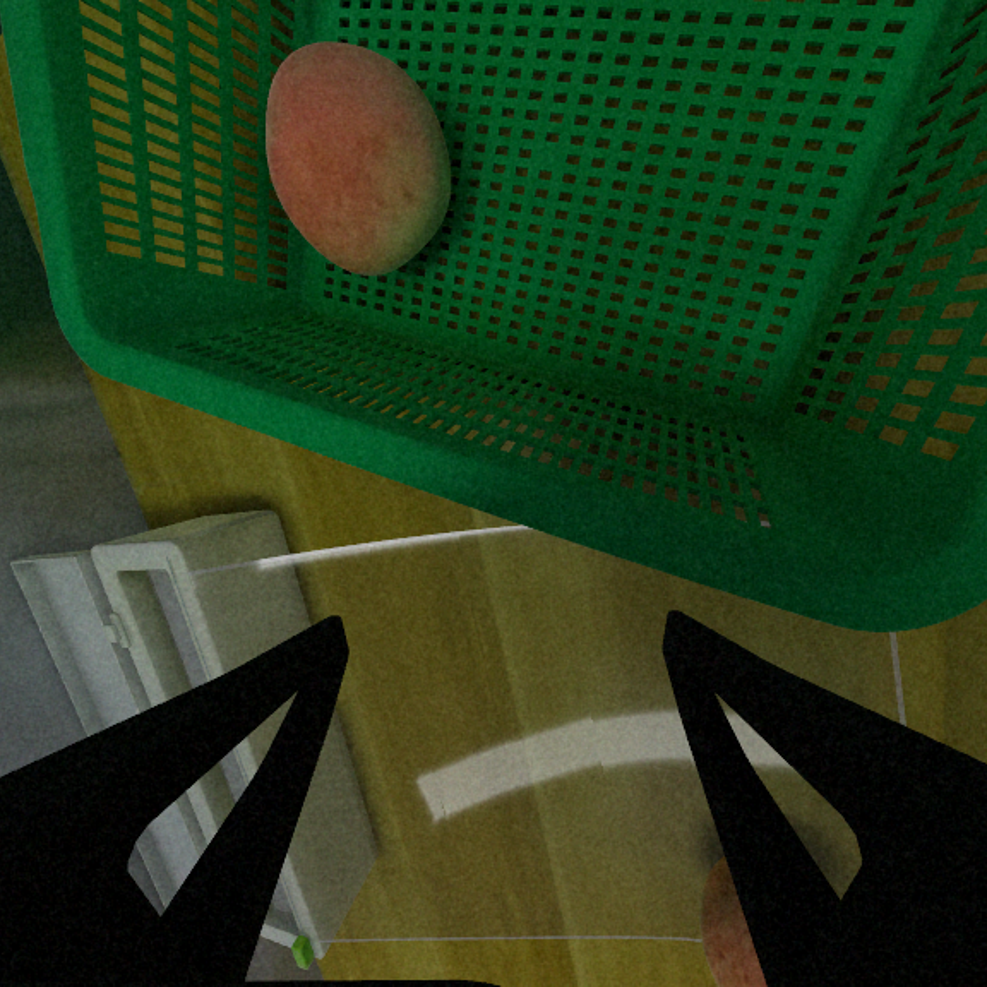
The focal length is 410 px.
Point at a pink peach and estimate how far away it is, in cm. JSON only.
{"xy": [372, 132], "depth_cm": 15.0}
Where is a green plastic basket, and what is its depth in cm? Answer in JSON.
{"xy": [939, 556], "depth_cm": 10.4}
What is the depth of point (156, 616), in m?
0.293
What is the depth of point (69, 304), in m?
0.174
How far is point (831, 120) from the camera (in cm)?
16.1
